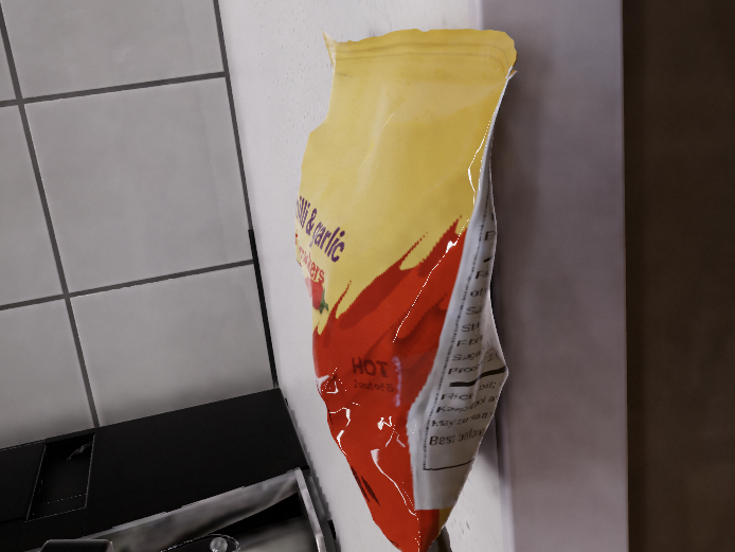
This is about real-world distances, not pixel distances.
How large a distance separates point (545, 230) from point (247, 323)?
0.68 metres

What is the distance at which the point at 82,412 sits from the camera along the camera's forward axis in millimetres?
816

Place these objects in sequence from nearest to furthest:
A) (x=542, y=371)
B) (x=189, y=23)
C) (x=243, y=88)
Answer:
1. (x=542, y=371)
2. (x=243, y=88)
3. (x=189, y=23)

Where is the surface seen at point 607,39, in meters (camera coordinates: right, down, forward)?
(0.056, -0.056, 0.177)

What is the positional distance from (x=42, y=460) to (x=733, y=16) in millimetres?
714

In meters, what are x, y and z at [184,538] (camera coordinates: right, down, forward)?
(-0.149, 0.212, 0.618)

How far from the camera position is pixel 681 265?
240 millimetres

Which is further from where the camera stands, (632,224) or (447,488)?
(632,224)

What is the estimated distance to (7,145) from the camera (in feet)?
2.35

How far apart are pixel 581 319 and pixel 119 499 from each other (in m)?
0.54

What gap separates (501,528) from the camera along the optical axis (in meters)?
0.22

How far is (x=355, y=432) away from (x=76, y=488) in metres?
0.59

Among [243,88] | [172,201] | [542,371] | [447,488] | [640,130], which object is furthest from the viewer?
[172,201]

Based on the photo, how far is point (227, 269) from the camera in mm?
814

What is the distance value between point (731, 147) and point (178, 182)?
624 millimetres

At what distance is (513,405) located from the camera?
20.0 cm

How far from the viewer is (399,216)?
0.16 meters

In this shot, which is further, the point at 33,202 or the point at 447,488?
the point at 33,202

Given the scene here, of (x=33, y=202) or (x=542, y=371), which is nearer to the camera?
(x=542, y=371)

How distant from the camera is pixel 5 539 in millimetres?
598

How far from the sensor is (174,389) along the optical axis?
0.84m

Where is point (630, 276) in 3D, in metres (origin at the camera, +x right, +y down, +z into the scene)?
(0.081, 0.000, 0.236)

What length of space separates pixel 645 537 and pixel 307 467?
0.42 metres
